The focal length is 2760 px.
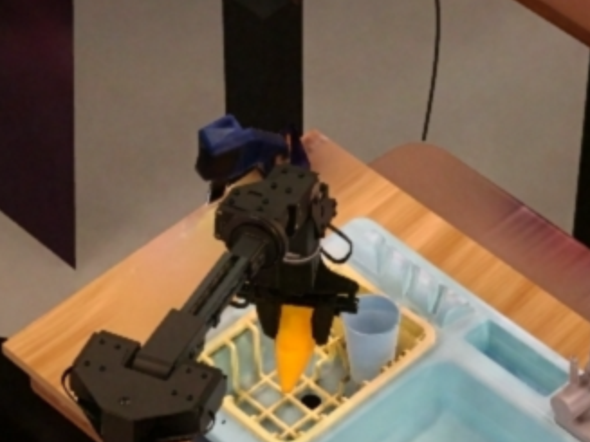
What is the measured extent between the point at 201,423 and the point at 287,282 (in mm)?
312

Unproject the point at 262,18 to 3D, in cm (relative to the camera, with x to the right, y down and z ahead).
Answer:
(-3.7, -22.9, 312.4)

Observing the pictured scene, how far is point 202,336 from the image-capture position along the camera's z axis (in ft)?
6.507

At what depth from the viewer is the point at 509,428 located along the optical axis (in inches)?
90.36

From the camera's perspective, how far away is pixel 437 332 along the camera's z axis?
2.330 m

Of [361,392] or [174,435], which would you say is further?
[361,392]

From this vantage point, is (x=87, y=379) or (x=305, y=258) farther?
(x=305, y=258)

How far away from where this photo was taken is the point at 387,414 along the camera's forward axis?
229.9 cm

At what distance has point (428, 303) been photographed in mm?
2337

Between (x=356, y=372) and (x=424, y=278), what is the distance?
102 millimetres

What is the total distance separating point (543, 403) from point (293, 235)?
29.5cm

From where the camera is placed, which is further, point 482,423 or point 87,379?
point 482,423

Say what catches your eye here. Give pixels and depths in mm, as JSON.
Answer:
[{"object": "yellow dish rack", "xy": [410, 327], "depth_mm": 2340}, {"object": "gray toy faucet knob", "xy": [563, 406], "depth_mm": 2211}, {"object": "blue clamp", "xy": [233, 154], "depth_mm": 2511}]

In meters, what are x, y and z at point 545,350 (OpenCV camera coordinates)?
(0.211, 0.109, 2.315)

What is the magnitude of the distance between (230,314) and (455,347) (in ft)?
0.636

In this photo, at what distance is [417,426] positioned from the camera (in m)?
2.324

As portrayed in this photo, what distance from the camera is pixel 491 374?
90.44 inches

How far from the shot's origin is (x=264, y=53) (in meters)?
3.161
